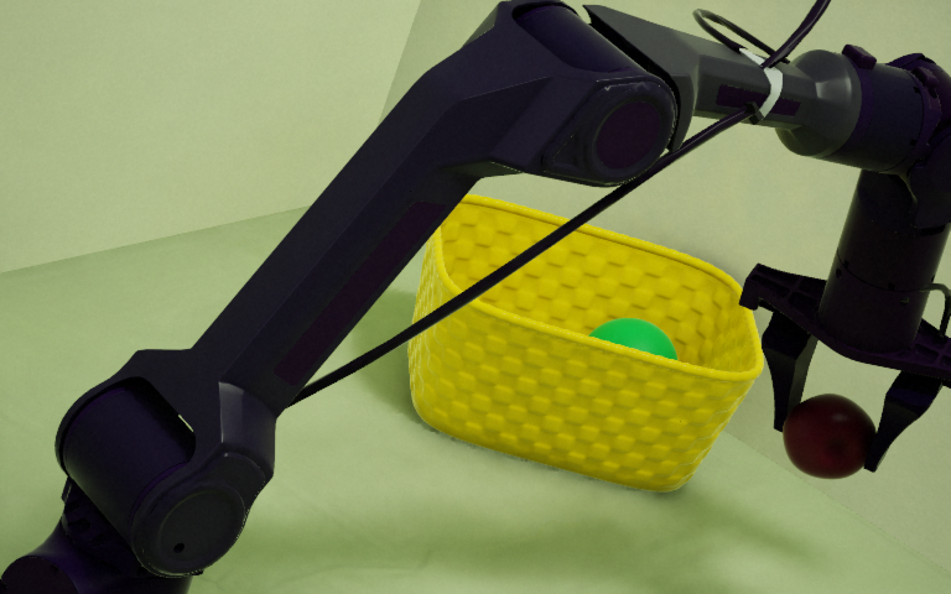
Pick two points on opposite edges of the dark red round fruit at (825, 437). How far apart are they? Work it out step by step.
Real size ≈ 5.0 cm
Edge pixels: (811, 476), (842, 396)
Apparent size = sqrt((842 - 811)^2 + (476 - 396)^2) = 86 px
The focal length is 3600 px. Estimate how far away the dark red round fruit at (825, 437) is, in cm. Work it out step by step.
Depth = focal length * real size / apparent size = 3600 * 5.0 / 86 = 209.3 cm
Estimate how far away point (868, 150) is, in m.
1.898
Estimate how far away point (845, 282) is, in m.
2.001
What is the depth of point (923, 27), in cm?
228.4
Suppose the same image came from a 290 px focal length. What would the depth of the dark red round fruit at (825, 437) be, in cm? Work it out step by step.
Depth = focal length * real size / apparent size = 290 * 5.0 / 86 = 16.9 cm
